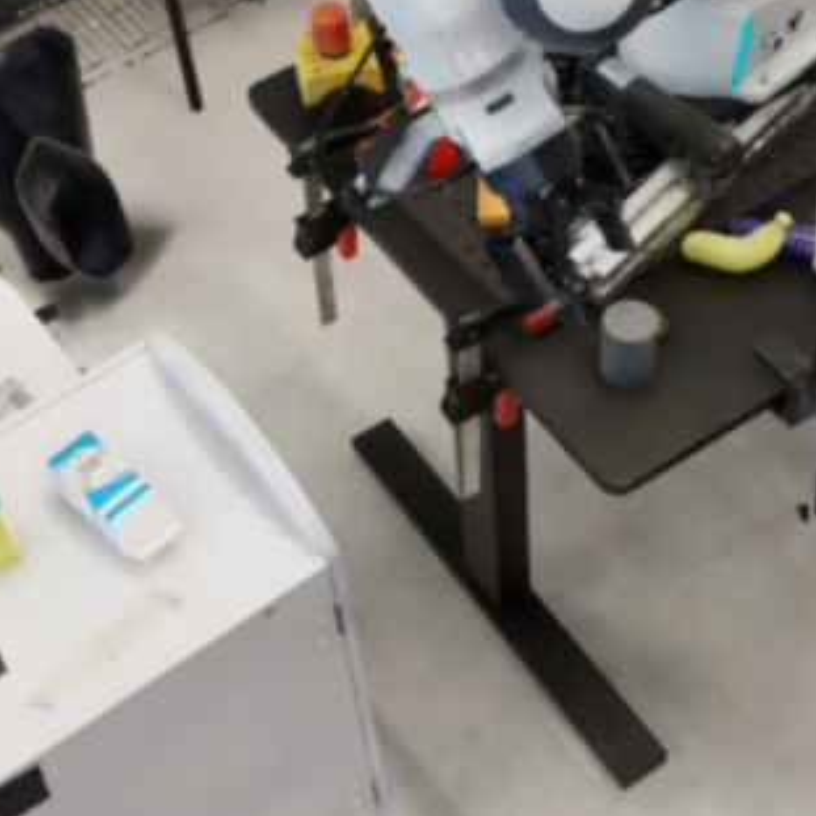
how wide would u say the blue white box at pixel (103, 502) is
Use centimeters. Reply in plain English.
Maybe 4.7cm.
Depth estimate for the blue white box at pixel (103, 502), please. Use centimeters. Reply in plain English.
It's roughly 99.4cm from the lens.
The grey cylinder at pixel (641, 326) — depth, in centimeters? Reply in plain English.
Roughly 115.4cm from the viewpoint.
